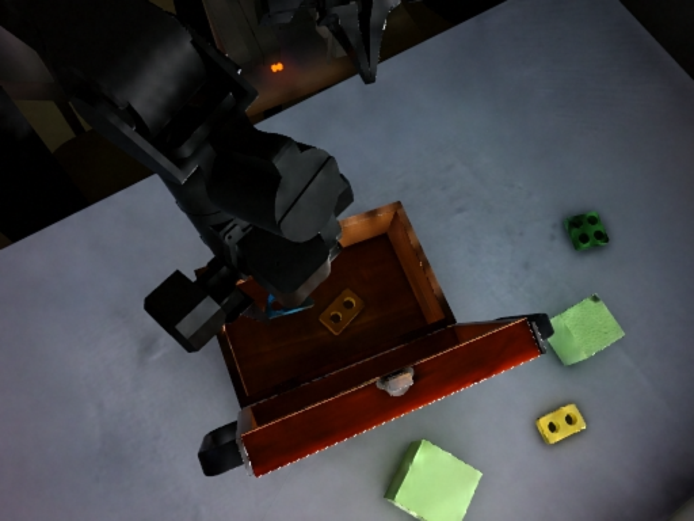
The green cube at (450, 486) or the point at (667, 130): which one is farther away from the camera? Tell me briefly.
Farther: the point at (667, 130)
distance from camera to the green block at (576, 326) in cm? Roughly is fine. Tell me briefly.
Looks like 58 cm.
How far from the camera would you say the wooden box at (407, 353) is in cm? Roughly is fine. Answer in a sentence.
Its depth is about 53 cm.
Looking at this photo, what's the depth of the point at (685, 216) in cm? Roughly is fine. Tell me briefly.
Close to 70 cm.
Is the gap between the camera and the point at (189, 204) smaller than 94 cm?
Yes.
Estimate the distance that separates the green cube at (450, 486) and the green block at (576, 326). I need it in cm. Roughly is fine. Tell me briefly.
About 21 cm, straight-line.
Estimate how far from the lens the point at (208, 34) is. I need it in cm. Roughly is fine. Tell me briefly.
Maybe 108 cm.
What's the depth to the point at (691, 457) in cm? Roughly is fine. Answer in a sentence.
It's 60 cm away.
